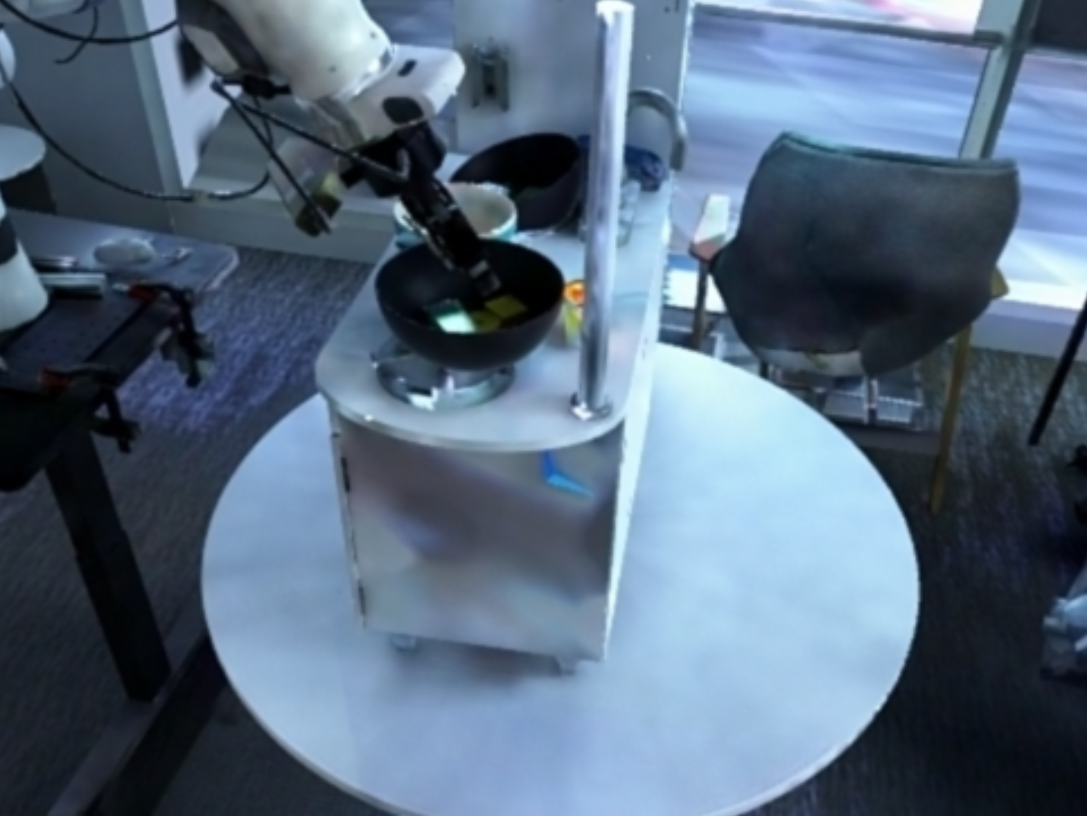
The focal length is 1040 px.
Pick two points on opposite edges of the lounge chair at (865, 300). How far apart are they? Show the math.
Physical span: about 75.2 cm
Edge pixels: (690, 243), (971, 335)
Span in the image = sqrt((971 - 690)^2 + (335 - 243)^2) = 296 px
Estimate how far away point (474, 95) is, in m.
1.29
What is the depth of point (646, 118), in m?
1.30
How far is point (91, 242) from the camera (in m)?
1.69
